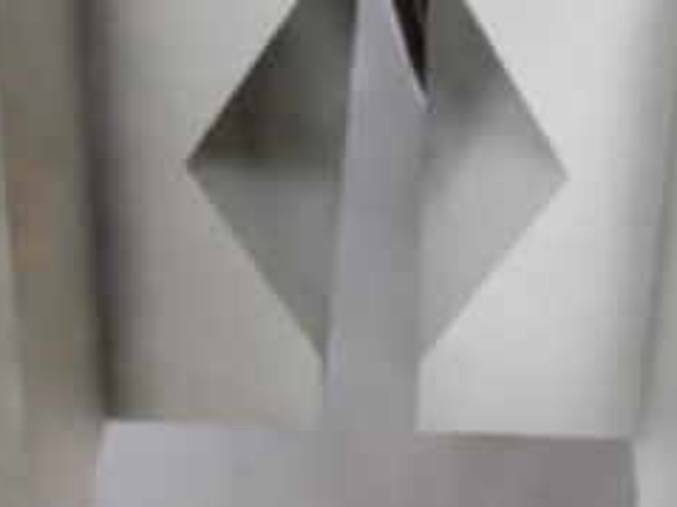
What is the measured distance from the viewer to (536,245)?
2.56 inches

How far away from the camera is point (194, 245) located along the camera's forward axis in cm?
6.6

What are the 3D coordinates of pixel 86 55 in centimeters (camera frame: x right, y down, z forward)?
(-0.8, -0.6, 6.2)

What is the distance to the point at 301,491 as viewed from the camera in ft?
0.607

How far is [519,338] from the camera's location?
67mm

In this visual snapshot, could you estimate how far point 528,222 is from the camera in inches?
2.56

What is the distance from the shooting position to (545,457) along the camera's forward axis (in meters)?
0.191

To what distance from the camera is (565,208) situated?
64 millimetres

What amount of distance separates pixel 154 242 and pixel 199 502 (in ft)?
0.392

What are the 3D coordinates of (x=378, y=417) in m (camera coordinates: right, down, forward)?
(0.004, 0.015, 0.186)

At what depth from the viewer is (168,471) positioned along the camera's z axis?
0.181m

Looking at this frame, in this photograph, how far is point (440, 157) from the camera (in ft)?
0.253

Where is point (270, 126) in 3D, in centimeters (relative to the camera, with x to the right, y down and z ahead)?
(-0.2, -0.5, 7.3)
